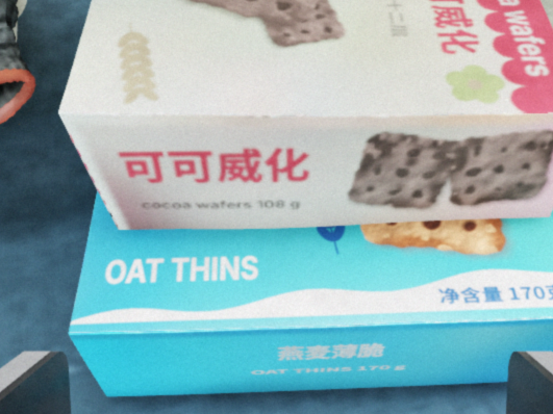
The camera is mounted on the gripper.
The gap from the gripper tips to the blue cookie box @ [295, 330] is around 6.2 cm.
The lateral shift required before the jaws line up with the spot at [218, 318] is 2.2 cm left.
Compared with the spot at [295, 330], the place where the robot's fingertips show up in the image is lower.
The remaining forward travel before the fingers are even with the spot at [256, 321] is 6.2 cm.
